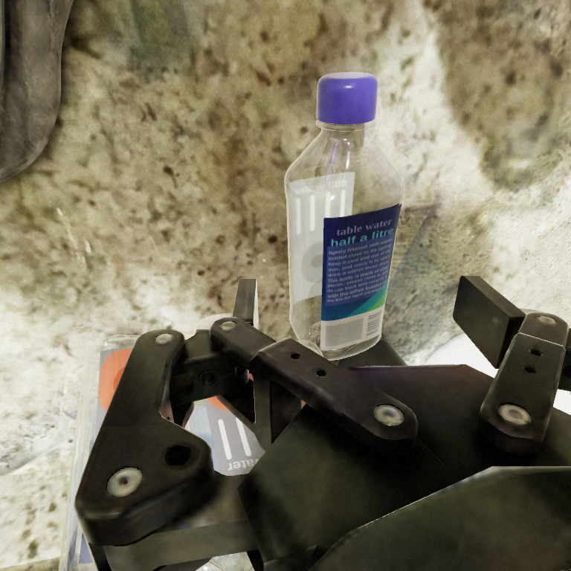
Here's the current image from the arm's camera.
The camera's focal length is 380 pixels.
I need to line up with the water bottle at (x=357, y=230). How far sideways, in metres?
0.010 m right, more or less.
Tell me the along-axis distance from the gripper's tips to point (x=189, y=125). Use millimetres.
Roughly 68 mm.
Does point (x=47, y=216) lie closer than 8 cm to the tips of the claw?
No.
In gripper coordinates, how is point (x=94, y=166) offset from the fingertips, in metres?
Move the gripper 0.132 m left, 0.046 m up and 0.055 m forward.
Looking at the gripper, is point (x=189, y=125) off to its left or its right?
For point (x=189, y=125), it's left.
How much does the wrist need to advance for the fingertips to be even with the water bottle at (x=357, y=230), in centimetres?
Approximately 4.2 cm.
